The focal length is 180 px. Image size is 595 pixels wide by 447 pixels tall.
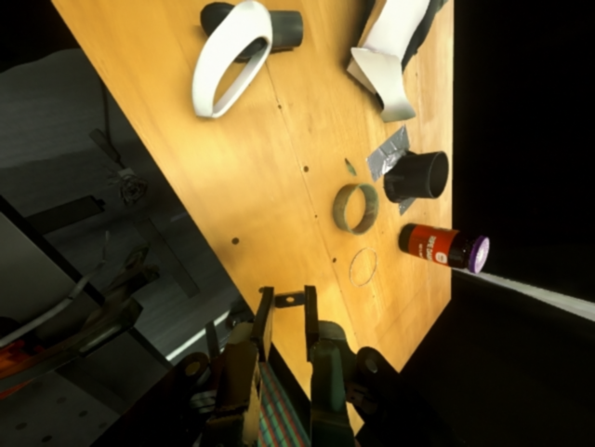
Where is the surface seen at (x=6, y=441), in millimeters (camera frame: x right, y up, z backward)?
(-238, -178, -151)

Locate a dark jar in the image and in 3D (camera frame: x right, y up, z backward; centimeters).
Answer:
(445, 239), at (27.2, -3.0, -33.8)

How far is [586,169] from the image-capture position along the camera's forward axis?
19.19 inches

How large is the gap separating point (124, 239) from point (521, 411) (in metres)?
1.453

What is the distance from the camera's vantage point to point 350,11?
0.241m

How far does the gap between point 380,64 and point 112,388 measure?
18.42 inches

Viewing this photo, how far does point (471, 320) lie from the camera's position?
2.119ft

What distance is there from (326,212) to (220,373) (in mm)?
237

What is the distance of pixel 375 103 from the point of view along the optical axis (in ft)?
0.974

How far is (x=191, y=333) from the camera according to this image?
1056mm

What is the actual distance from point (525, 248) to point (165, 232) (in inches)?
58.06

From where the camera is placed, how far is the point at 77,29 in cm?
13.0

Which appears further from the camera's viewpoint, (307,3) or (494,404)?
(494,404)

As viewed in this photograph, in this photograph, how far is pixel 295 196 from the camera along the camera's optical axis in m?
0.250

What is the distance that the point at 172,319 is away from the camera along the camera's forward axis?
3.241 feet

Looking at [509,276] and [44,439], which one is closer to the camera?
[44,439]

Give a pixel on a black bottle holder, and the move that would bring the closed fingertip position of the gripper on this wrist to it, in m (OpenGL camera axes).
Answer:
[411, 169], offset (0.200, 0.142, -0.191)

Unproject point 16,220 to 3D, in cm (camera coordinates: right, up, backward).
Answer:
(-22.0, 0.3, -14.4)

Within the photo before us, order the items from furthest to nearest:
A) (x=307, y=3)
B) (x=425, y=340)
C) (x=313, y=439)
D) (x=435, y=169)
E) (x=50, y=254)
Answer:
(x=425, y=340)
(x=435, y=169)
(x=307, y=3)
(x=50, y=254)
(x=313, y=439)

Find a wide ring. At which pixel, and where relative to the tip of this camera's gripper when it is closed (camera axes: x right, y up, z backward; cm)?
[365, 188], offset (11.8, 10.6, -18.1)
